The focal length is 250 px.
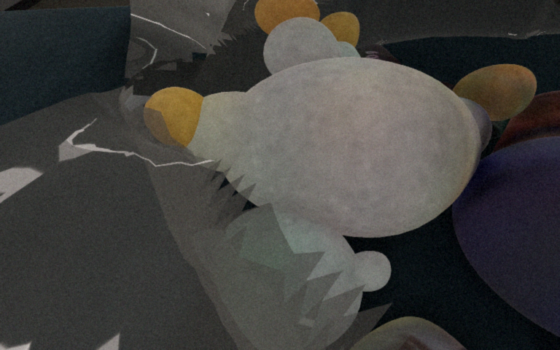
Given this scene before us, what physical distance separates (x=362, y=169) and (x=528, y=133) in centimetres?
8.3

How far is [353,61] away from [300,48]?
0.033 metres

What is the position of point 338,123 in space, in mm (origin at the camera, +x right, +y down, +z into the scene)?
(17, -15, 75)

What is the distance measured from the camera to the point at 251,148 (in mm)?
84

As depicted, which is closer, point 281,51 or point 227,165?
point 227,165

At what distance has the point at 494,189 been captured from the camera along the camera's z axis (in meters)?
0.079

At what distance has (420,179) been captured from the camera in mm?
75

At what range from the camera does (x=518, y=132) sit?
10.8cm

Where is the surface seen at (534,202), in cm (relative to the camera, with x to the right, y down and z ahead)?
(7.0, 0.7, 7.0)

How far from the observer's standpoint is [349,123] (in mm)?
74

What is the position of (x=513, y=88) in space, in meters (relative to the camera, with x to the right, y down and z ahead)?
(0.087, -0.032, 0.095)

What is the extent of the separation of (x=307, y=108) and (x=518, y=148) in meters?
0.074

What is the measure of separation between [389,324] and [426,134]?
63 millimetres

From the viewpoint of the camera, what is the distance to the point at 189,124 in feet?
0.275

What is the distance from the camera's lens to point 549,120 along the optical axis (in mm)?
104

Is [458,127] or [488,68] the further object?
[488,68]

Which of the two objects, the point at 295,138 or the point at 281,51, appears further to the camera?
the point at 281,51

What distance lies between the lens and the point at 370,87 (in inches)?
3.02

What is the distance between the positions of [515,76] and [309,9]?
0.093 metres

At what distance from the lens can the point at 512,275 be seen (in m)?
0.070

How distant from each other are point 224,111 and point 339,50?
6.4 centimetres
